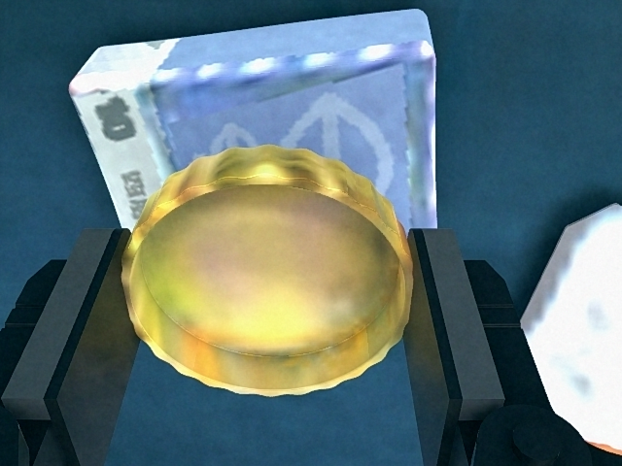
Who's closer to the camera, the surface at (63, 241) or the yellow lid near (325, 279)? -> The yellow lid near (325, 279).
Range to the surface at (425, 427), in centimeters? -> 9.4 cm.
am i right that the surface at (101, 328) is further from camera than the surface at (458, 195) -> No.
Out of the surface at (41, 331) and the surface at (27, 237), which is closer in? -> The surface at (41, 331).
